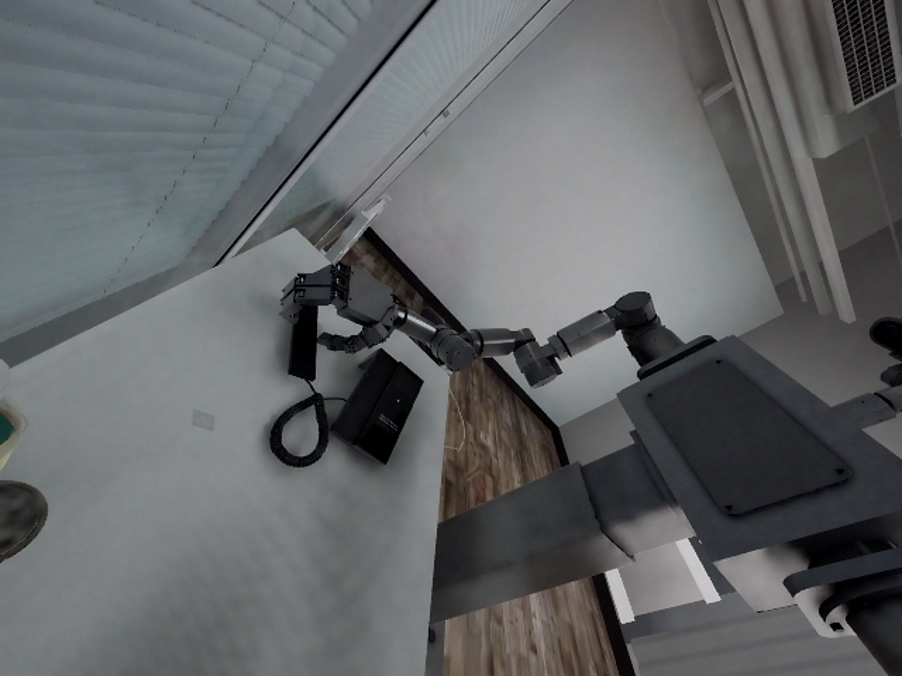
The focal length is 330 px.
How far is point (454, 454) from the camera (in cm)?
222.7
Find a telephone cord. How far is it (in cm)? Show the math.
Location: (322, 447)
Opposite edges: (284, 464), (322, 394)
Size in pixels = √((322 - 284)² + (464 - 394)²) = 80 px
Real size ≈ 12.4 cm
Distance from the camera = focal length · real size / size in pixels = 330 · 12.4 / 80 = 51.1 cm
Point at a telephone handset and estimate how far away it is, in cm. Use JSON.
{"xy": [305, 368], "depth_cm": 56.4}
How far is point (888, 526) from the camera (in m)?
0.352
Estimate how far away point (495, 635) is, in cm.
162.5
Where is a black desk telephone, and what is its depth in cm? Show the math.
Location: (365, 420)
Opposite edges: (356, 450), (397, 360)
Size in pixels = √((397 - 356)² + (450 - 360)²) = 99 px
Real size ≈ 19.4 cm
Distance from the camera = focal length · real size / size in pixels = 330 · 19.4 / 99 = 64.7 cm
